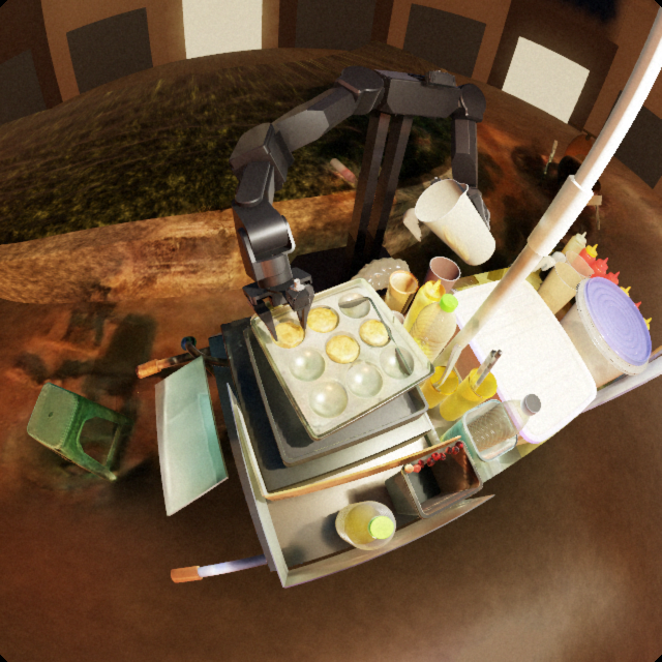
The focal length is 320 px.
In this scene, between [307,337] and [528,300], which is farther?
[528,300]

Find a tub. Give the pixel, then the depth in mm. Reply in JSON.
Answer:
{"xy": [575, 320], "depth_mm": 617}

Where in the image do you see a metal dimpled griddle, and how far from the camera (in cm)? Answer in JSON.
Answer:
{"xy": [352, 396], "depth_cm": 51.3}

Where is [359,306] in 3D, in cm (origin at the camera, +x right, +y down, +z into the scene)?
(5.7, -4.9, 63.6)

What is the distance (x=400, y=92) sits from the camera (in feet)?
2.333

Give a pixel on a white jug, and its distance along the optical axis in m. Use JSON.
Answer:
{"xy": [437, 214], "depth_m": 0.623}

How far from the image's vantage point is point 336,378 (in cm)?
52.9

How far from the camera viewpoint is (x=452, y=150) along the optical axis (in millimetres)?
897

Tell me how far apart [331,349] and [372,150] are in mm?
825

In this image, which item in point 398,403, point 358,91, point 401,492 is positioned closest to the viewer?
point 401,492

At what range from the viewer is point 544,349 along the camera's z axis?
0.618 m

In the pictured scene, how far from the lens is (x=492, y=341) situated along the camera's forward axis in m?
0.615

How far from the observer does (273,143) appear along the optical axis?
0.551 m

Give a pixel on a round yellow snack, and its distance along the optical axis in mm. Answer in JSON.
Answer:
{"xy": [293, 334], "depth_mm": 563}

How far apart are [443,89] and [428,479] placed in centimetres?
104.6

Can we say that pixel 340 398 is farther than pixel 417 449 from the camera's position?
No

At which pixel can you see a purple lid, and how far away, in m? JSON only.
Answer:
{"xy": [624, 330], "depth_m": 0.542}

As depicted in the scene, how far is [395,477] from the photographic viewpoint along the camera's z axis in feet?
1.628

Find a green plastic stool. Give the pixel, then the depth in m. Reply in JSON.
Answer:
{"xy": [69, 416], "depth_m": 0.983}

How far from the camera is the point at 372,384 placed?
21.43 inches

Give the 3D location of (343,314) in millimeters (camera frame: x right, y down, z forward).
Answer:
(24, -30, 602)

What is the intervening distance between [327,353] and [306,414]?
0.392 ft

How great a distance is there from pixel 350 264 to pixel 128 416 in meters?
1.394
